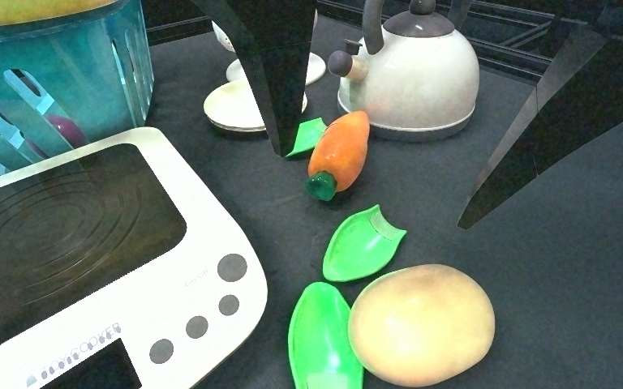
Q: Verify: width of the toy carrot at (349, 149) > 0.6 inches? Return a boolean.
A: True
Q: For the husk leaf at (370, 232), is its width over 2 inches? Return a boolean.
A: False
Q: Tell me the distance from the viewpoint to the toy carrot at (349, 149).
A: 7.6 inches.
